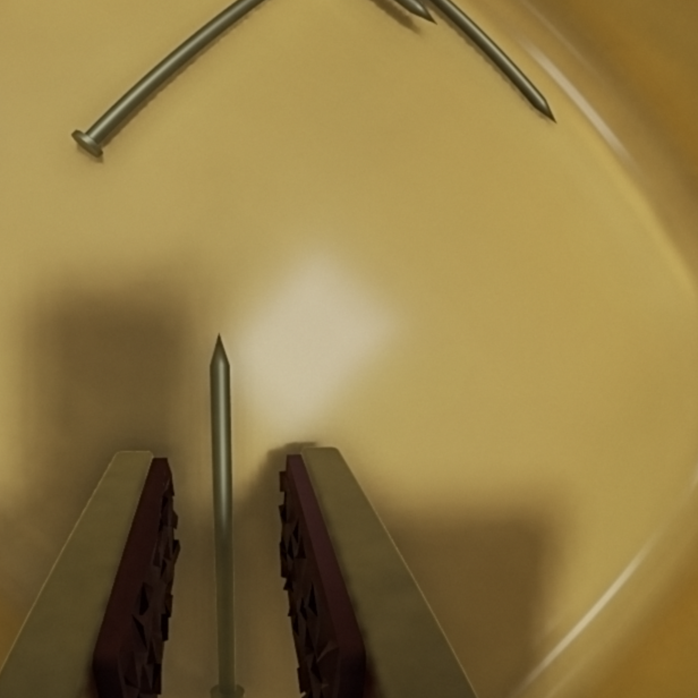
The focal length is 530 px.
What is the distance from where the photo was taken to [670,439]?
0.099 meters

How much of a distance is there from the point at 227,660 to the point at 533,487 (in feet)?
0.199

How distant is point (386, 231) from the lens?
0.084 meters

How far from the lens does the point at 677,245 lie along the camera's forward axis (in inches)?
3.92

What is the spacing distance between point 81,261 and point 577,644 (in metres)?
0.116

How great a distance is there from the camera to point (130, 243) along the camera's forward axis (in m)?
0.075

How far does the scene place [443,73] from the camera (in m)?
0.088

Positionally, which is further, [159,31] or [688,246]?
[688,246]

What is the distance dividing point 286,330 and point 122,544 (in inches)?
1.70

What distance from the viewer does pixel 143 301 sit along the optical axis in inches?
2.95

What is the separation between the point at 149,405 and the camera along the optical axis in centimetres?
7.5

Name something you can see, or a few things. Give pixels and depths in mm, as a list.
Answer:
- grey nail [119,111]: 71 mm

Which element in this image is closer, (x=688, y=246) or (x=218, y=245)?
(x=218, y=245)

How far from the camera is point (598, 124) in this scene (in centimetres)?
9.5

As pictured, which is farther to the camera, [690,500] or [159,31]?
[690,500]

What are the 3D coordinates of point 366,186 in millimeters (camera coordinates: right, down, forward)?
(4, -26, 84)

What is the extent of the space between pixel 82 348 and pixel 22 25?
0.207 ft

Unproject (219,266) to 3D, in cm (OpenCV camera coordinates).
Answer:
(-1.9, -1.3, 7.8)
